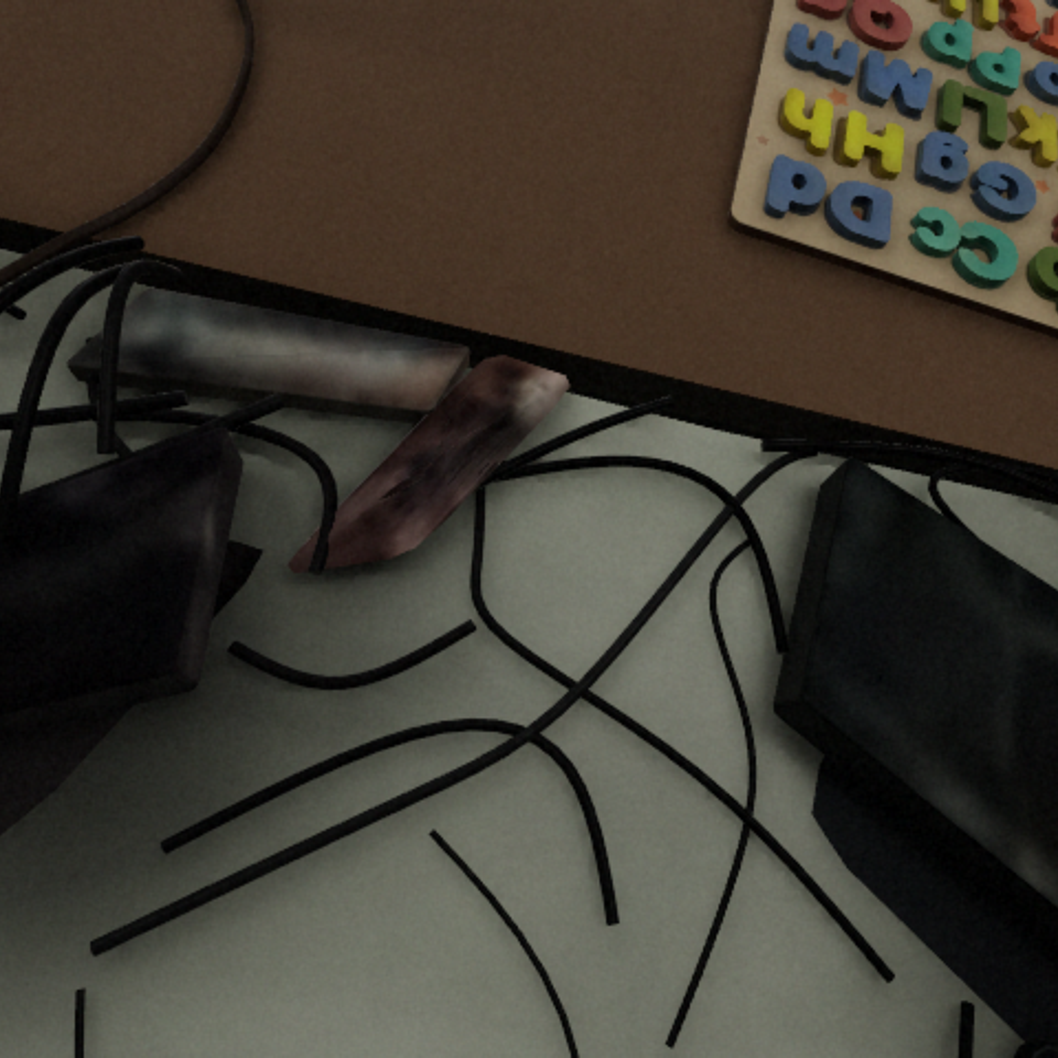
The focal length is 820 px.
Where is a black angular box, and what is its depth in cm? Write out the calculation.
Location: (142, 598)
Edges: (57, 485), (112, 709)
Apparent size = √((112 - 57)² + (709 - 485)²) = 231 px
Actual size ≈ 7.3 cm
Depth = focal length · actual size / apparent size = 820 · 7.3 / 231 = 25.9 cm
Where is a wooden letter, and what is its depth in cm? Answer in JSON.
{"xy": [981, 69], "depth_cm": 45.2}
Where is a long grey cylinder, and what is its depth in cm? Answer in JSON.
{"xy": [389, 369], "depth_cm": 31.9}
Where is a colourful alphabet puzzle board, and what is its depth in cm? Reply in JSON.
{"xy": [794, 236], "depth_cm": 38.6}
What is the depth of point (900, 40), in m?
0.445
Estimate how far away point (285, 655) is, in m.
0.286
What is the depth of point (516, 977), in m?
0.267
